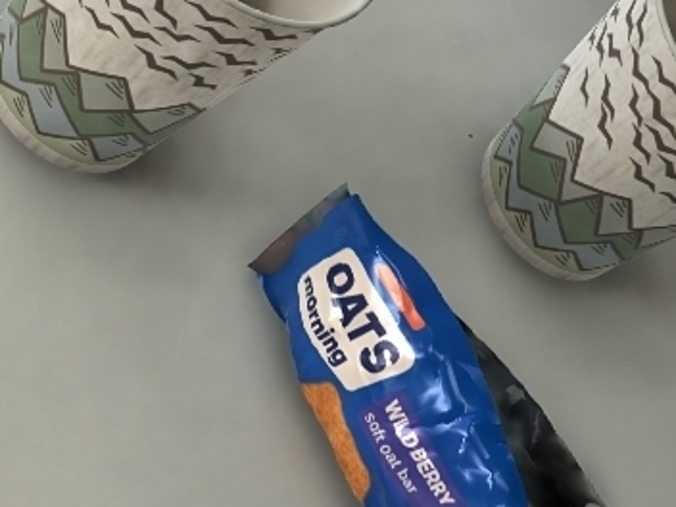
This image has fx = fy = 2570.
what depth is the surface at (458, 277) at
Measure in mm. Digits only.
836
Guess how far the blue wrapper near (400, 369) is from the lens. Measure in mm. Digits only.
755
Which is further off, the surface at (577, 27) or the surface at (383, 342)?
surface at (577, 27)
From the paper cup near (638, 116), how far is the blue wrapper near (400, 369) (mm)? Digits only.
110
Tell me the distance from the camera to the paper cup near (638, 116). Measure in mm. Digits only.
784
